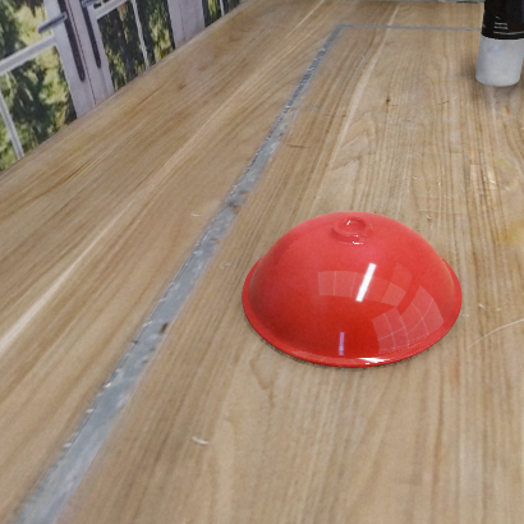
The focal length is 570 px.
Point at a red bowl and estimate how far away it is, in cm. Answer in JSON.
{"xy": [327, 313], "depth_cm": 36.6}
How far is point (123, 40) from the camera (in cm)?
82.9
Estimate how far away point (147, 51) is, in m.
0.91
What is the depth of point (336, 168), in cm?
59.6
